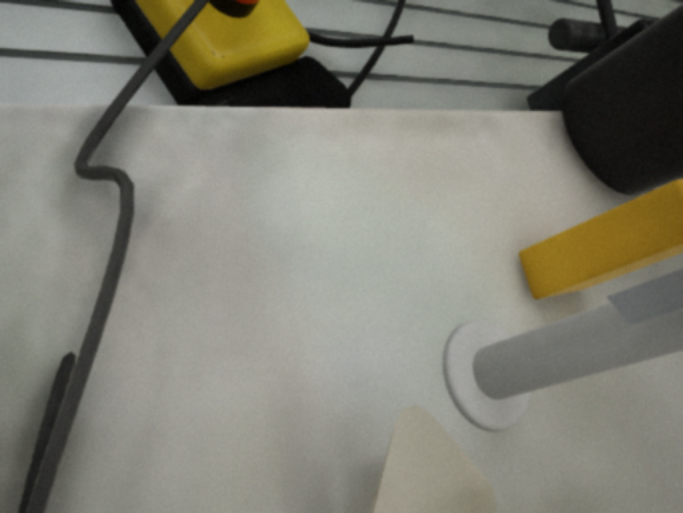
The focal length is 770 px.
> Which of the two, point column 411, row 14 or point column 682, row 231, is further from the camera?
Point column 411, row 14, it's more distant.
> I want to know how far the yellow rectangular bar near column 632, row 238 is from the camera. Answer in inches.
Somewhere near 13.0 inches.
> Point column 358, row 237 and point column 496, row 88: which is further from the camera?
Point column 496, row 88 is farther.
> Which is the more faraway one, point column 667, row 2 or point column 503, row 187?
Point column 667, row 2.
> What's the z-distance of point column 28, row 346 from the camera, in inches?
Close to 9.3 inches.
